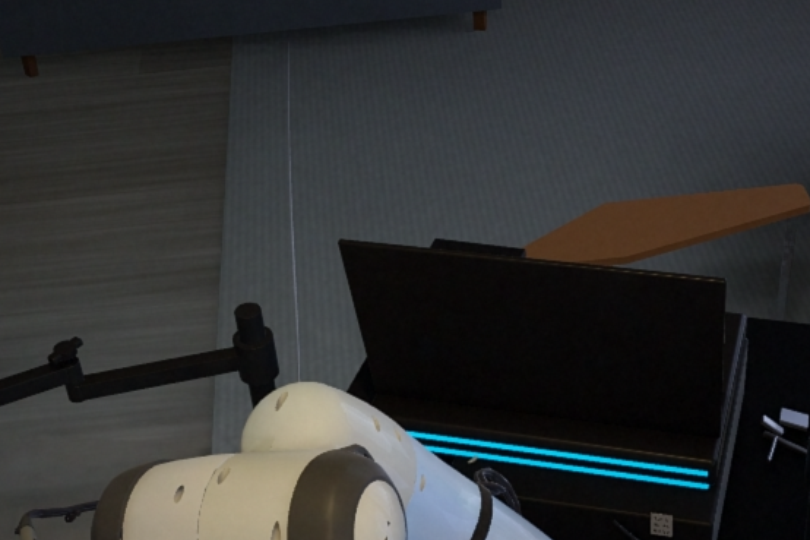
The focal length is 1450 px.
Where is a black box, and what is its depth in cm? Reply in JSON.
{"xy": [613, 404], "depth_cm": 169.1}
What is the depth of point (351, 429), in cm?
100.4
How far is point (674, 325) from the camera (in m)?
1.554
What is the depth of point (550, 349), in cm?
164.2
